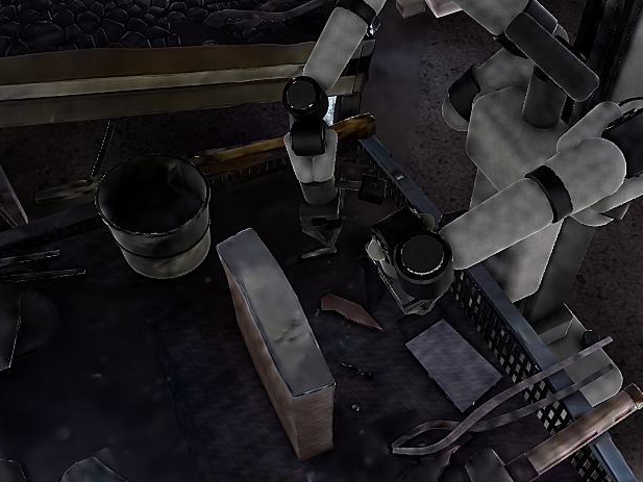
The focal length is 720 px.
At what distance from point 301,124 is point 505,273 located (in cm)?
48.5

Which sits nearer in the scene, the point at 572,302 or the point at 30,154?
the point at 572,302

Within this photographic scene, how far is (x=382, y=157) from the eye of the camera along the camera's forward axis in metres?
1.542

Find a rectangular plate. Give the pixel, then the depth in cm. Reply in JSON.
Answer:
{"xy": [446, 353], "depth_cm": 133.0}

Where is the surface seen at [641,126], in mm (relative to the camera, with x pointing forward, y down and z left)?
(804, -129, -360)

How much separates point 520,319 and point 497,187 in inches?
9.80

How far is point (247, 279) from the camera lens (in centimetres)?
114.3

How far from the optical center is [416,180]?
7.422 ft

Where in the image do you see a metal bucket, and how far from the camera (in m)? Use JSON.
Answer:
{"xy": [174, 204], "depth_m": 1.411}

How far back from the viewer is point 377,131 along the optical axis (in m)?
2.376

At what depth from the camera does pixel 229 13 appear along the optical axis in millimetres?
1529

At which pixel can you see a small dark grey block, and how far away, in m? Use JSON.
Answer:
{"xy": [14, 480], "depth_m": 1.164}

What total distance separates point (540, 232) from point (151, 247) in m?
0.685

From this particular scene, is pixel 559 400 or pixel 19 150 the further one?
pixel 19 150

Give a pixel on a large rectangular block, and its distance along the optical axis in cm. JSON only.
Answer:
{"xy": [258, 318], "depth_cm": 109.9}

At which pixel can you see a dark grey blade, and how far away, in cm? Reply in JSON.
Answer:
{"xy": [424, 479], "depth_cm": 118.2}

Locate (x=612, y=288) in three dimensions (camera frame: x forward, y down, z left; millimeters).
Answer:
(1998, 134, -815)

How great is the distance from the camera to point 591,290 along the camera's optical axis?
1.995 meters

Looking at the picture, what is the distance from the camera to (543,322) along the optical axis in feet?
5.260

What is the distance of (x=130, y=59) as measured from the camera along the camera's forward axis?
4.382 ft

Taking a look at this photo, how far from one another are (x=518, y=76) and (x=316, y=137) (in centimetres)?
36.1

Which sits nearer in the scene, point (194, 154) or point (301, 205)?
point (301, 205)
